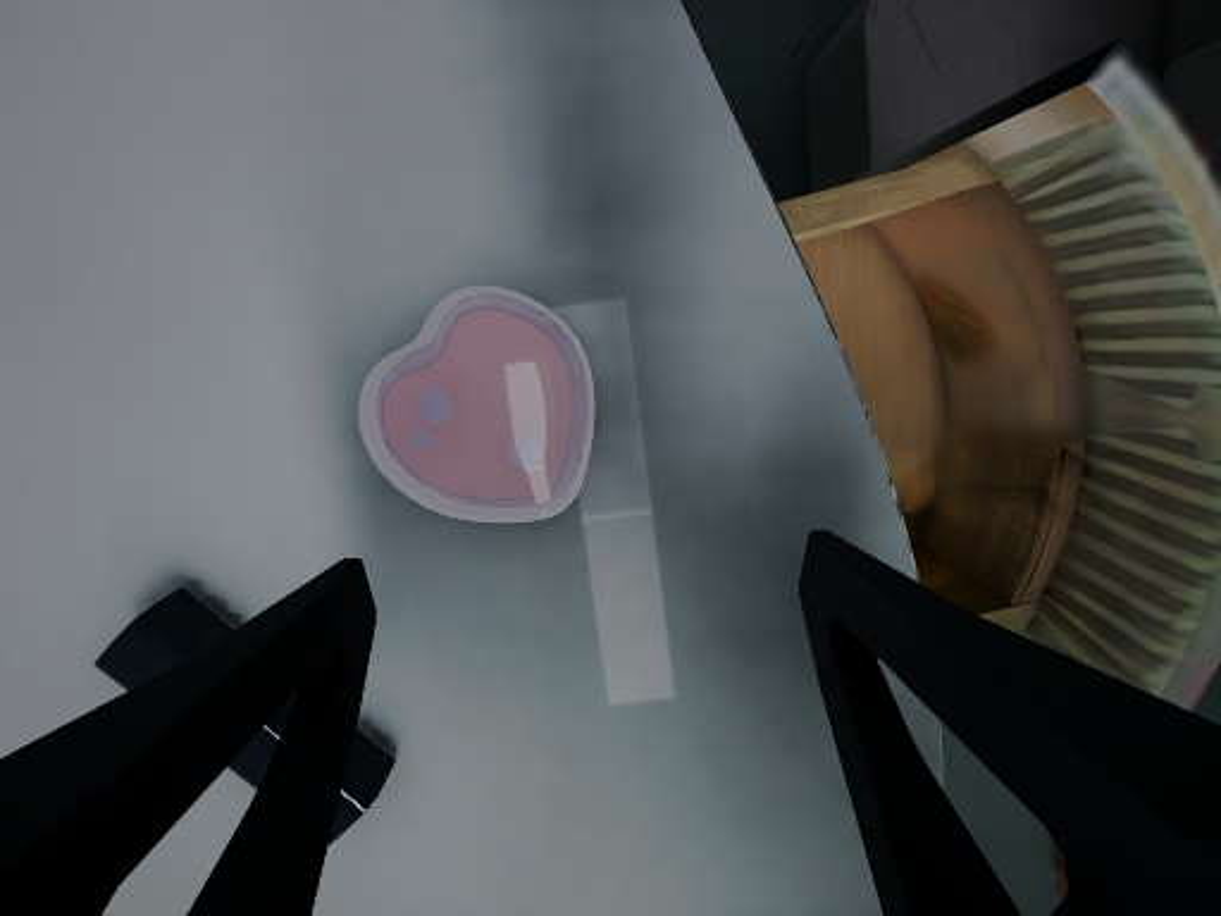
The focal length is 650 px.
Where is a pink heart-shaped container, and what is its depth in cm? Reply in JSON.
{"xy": [454, 425], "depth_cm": 14.5}
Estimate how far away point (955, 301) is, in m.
0.352
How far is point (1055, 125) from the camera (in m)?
0.231
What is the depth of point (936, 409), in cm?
40.5
